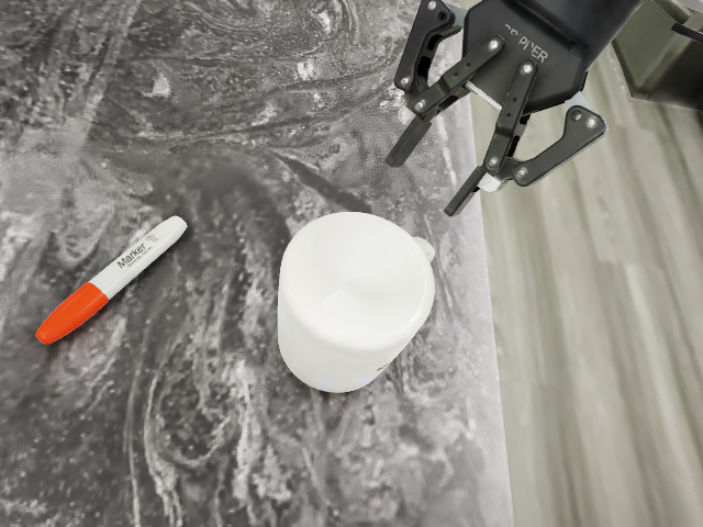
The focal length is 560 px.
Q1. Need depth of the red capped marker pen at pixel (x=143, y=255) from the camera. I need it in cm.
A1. 43.3 cm.

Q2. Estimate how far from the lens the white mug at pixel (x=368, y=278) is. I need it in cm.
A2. 35.4 cm.

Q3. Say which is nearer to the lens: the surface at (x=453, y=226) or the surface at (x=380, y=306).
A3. The surface at (x=380, y=306).

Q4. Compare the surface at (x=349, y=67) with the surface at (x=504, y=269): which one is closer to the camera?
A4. The surface at (x=349, y=67).

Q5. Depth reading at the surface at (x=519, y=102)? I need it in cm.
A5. 33.2 cm.

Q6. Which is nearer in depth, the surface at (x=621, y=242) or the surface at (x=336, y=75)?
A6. The surface at (x=336, y=75).

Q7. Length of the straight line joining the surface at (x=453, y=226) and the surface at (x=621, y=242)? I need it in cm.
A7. 158.3 cm.

